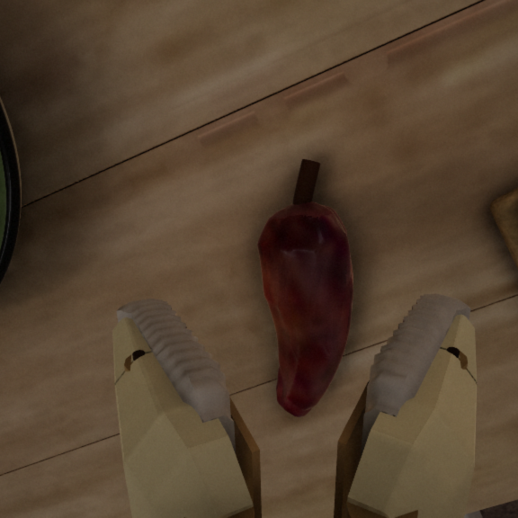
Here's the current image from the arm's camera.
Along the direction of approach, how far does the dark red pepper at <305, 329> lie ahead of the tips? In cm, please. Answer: about 6.0 cm
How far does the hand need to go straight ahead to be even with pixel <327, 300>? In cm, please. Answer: about 5.6 cm
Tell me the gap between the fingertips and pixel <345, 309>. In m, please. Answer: about 0.075 m
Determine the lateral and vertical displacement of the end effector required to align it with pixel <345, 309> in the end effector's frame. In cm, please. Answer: right: 2.9 cm and down: 2.8 cm
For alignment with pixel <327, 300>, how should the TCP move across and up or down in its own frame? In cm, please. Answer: right: 1.9 cm and down: 1.9 cm
